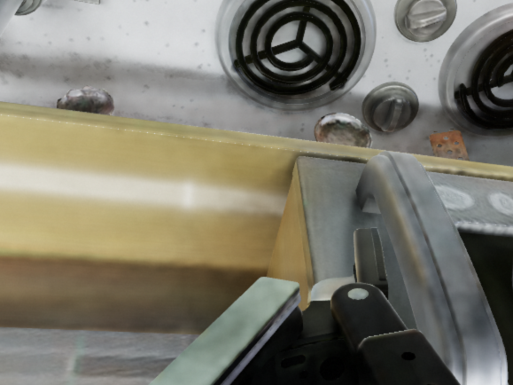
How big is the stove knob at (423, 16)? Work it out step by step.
Actual size ≈ 3.4 cm
Edges: (409, 31), (440, 0)
Size in pixels = sqrt((440 - 409)^2 + (31 - 0)^2) = 44 px
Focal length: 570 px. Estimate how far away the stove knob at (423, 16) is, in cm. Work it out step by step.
Depth = focal length * actual size / size in pixels = 570 * 3.4 / 44 = 44.0 cm
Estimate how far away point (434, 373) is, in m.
0.09
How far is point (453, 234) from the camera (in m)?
0.18
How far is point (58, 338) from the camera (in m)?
0.30
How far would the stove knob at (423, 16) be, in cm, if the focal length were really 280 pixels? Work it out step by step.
Depth = focal length * actual size / size in pixels = 280 * 3.4 / 44 = 21.6 cm
